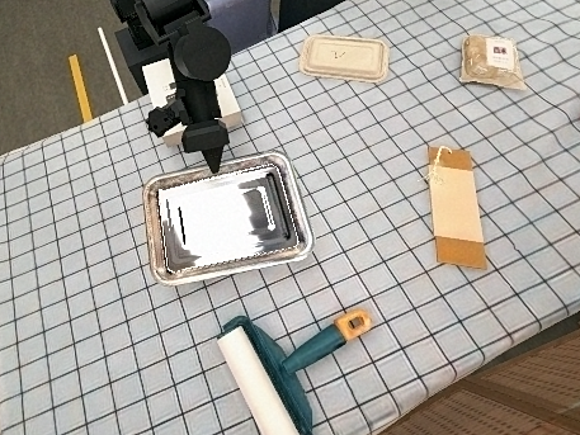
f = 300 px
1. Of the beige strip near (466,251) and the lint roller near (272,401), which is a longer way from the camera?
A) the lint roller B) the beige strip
B)
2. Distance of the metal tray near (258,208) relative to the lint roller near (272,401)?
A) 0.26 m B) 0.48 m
A)
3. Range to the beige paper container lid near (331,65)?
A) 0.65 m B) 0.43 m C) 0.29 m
A)
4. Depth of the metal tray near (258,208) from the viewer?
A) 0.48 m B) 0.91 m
A)
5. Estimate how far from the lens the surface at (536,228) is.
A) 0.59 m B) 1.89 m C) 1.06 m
A)
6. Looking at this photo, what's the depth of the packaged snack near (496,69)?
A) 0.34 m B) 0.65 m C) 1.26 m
B)
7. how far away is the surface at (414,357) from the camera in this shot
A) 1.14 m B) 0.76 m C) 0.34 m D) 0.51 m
D)
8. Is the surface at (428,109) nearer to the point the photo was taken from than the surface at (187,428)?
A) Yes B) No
B)
